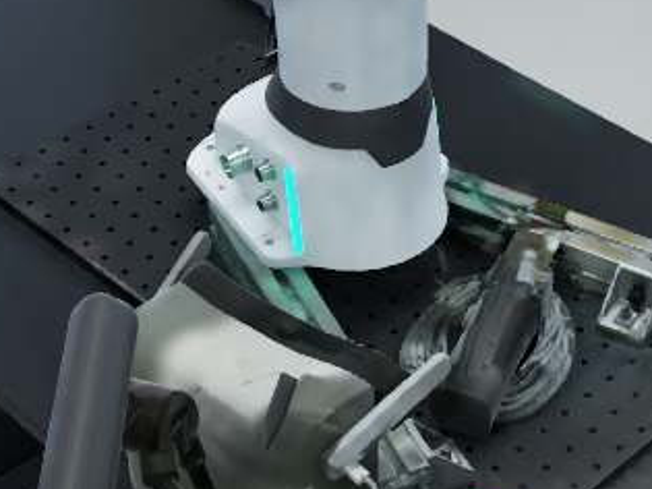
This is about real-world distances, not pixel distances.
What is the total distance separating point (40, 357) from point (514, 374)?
36.0 centimetres

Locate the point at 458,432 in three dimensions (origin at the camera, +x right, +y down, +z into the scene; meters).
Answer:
(0.095, 0.135, 1.280)

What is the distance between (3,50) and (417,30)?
0.56m

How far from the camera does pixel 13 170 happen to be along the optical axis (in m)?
1.53

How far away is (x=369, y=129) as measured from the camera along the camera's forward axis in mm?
1290

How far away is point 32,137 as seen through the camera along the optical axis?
158.6cm

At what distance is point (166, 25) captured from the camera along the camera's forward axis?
1722 mm

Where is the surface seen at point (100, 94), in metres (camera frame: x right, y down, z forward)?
(-0.205, -0.137, 1.635)

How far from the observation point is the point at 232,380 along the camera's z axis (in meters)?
1.13

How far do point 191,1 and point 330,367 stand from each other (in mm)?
711

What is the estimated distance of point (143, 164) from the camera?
5.046ft

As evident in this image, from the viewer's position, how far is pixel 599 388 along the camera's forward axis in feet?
4.30

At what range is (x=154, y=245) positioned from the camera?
1.45 metres

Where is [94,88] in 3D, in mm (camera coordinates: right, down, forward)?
(-212, -143, 1643)

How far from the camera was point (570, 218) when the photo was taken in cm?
140.2

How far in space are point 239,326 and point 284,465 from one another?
0.10 metres

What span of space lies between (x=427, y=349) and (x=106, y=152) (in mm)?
378
